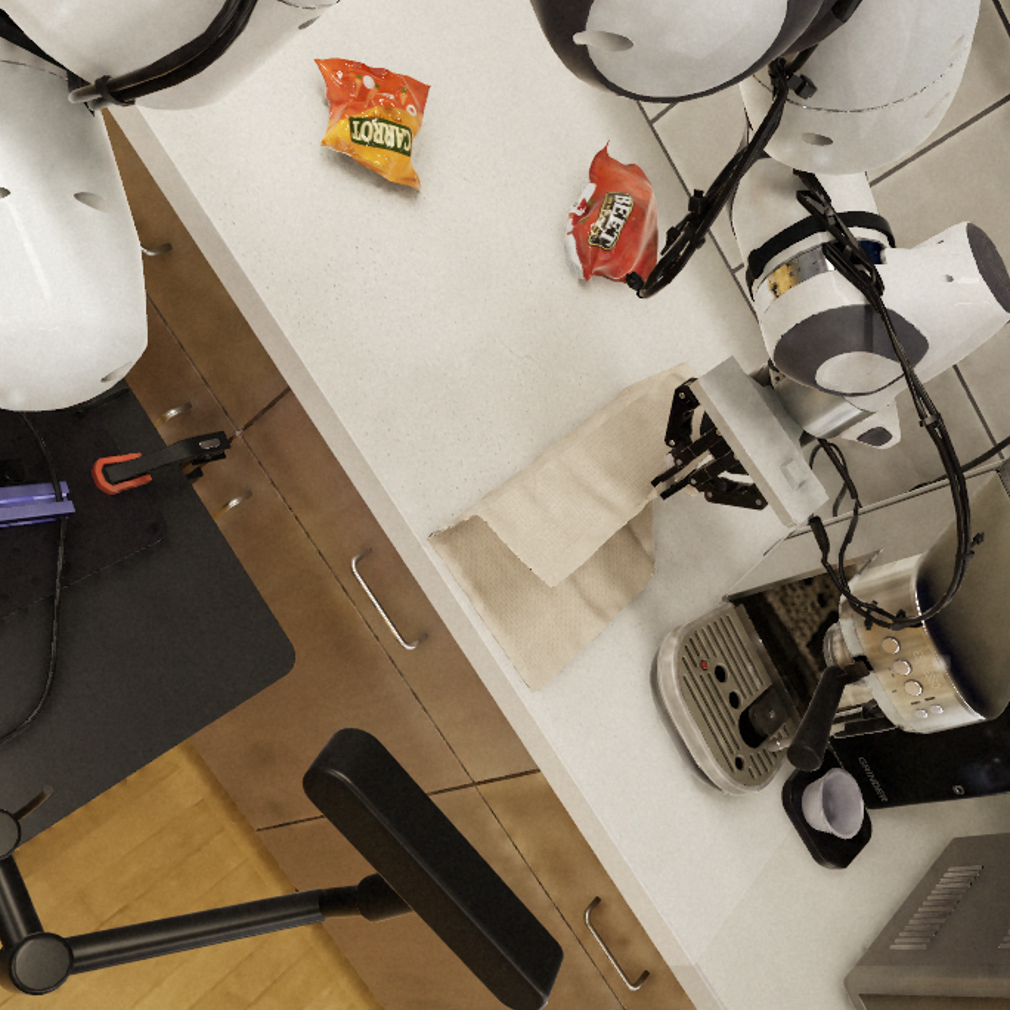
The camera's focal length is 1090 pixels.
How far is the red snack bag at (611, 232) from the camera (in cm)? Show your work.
True span ≈ 12.9 cm
Edges: (611, 156), (611, 280)
Span in pixels = 280 − 156 = 124 px
Depth = focal length × true span / span in pixels = 1090 × 12.9 / 124 = 113.4 cm
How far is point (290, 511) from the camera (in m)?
1.118
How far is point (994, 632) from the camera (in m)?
0.978
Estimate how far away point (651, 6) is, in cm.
34.5
